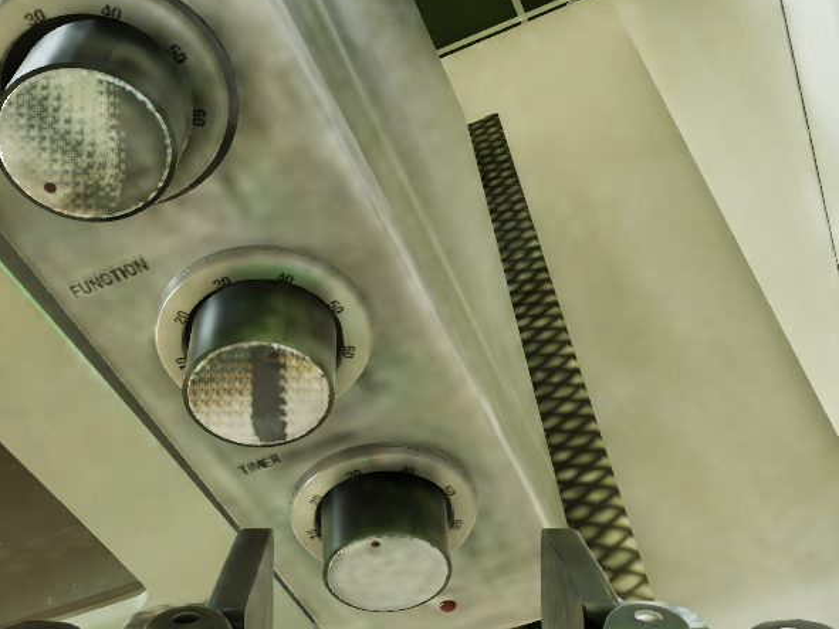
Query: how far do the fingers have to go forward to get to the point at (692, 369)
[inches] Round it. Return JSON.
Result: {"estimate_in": 6}
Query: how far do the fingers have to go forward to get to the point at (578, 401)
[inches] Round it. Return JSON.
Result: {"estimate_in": 7}
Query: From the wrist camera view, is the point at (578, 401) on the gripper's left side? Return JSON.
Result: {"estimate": false}
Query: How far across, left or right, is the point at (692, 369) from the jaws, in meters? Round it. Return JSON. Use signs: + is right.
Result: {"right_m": 0.11}
